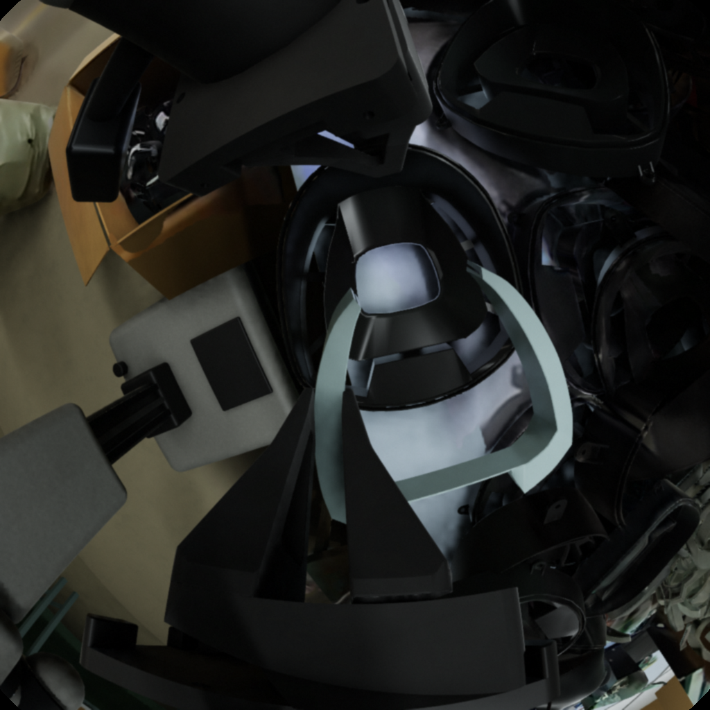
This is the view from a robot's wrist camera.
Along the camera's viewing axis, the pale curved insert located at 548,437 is 12 centimetres out.
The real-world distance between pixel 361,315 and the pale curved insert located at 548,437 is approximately 11 centimetres.
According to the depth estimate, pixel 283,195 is 55 centimetres from the camera.
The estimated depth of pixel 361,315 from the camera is 18 centimetres.
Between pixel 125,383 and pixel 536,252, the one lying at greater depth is pixel 125,383.
